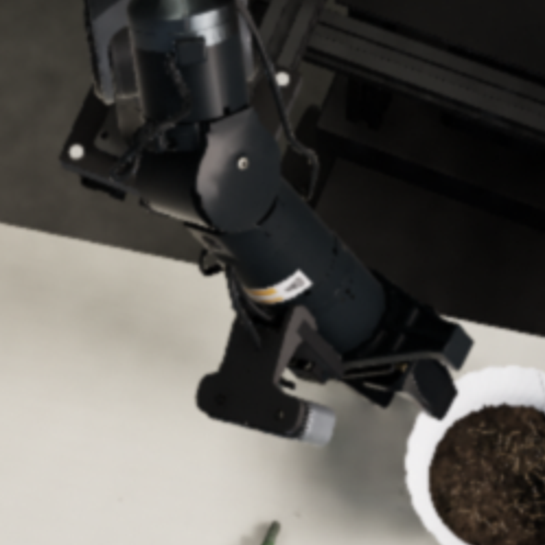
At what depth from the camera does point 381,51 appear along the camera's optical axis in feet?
5.62

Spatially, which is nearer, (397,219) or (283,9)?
(283,9)

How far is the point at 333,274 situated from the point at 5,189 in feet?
3.61

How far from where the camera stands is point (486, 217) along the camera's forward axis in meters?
2.23

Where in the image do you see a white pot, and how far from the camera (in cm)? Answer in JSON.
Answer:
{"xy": [469, 388], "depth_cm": 153.2}

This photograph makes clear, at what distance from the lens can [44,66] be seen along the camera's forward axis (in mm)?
2492

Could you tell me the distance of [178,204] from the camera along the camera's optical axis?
133.7 centimetres

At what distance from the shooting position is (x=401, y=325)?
141.6 centimetres

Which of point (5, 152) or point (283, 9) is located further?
point (5, 152)

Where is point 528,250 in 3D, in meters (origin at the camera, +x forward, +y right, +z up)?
(2.221, 0.222, 0.019)

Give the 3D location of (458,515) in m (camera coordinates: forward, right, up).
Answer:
(1.532, 0.111, -0.145)

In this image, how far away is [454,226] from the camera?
222.9cm

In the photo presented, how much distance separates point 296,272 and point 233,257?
3.6cm

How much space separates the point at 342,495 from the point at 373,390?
0.373ft

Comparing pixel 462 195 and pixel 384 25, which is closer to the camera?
pixel 384 25

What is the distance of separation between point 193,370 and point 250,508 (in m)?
0.10

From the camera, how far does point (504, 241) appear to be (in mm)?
2223

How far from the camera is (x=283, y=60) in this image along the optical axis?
1.67m
